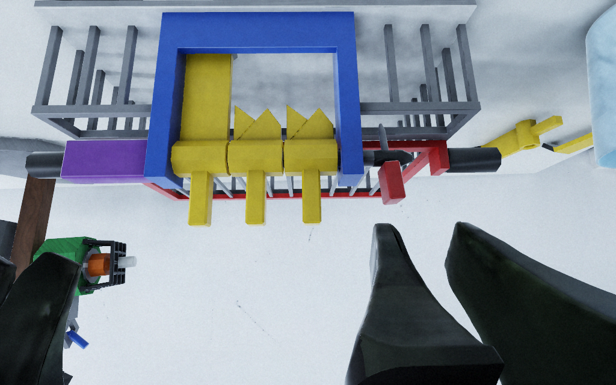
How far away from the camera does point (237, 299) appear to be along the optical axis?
0.468 metres

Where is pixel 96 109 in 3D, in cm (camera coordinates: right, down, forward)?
(-10.9, -4.3, 16.1)

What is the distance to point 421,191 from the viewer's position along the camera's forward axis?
1.628 ft

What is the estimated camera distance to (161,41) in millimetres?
162

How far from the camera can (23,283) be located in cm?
15.6

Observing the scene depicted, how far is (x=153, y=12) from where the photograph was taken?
0.545ft

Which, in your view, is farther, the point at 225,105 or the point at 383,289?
the point at 225,105

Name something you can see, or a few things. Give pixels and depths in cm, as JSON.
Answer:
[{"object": "yellow toothed cylinder", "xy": [319, 147], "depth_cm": 15.1}, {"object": "purple block", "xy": [124, 159], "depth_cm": 15.1}, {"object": "linchpin", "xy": [387, 178], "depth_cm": 14.9}, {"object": "black slatted bracket", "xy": [115, 258], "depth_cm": 37.1}]

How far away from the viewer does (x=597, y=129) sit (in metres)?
0.176

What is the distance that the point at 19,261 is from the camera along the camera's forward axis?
35.1 cm

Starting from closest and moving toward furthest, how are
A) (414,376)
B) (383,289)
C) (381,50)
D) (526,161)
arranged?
1. (414,376)
2. (383,289)
3. (381,50)
4. (526,161)

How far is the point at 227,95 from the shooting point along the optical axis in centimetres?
16.4

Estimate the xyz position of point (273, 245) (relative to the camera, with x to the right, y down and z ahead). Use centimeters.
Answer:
(-5.4, 8.2, 48.6)

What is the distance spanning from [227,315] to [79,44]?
387mm

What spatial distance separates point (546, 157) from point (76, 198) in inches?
28.11

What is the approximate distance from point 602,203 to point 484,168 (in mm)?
438

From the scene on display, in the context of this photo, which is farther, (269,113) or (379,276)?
(269,113)

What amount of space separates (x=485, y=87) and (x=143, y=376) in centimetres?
55.1
